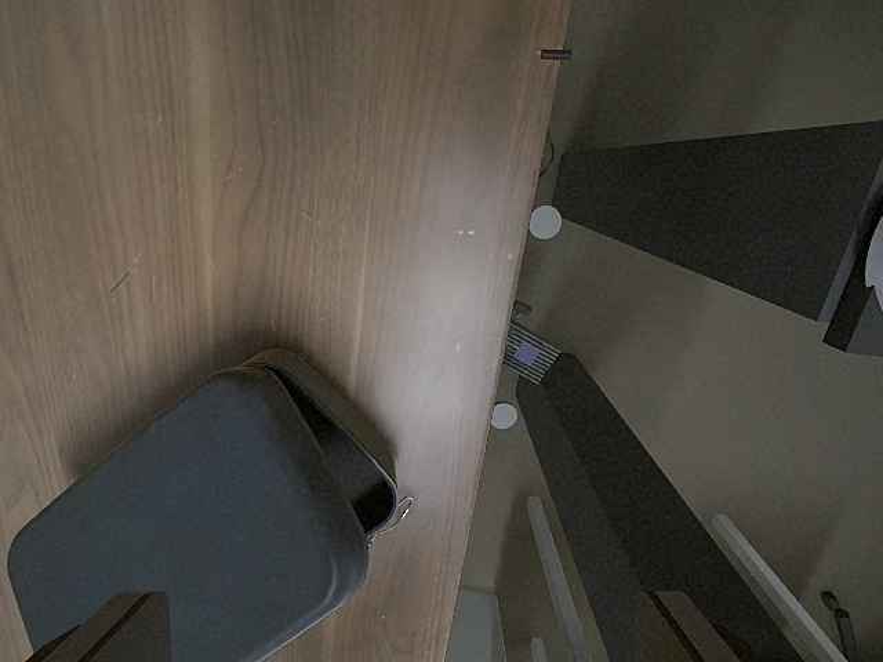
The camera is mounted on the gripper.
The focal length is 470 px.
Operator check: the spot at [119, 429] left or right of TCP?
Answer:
left
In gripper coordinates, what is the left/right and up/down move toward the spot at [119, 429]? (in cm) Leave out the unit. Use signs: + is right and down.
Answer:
(-24.6, 4.3)
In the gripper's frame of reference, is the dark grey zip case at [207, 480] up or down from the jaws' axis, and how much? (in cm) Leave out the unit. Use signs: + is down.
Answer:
4.4
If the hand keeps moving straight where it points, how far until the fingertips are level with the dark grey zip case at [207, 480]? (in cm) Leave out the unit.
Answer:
17.7
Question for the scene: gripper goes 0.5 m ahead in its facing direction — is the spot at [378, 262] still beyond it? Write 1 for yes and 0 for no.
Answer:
0
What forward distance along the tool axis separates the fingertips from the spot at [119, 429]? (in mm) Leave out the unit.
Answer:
278
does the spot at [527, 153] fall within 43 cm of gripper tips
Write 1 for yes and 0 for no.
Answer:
1
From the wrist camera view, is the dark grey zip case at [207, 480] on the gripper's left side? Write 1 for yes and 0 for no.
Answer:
1
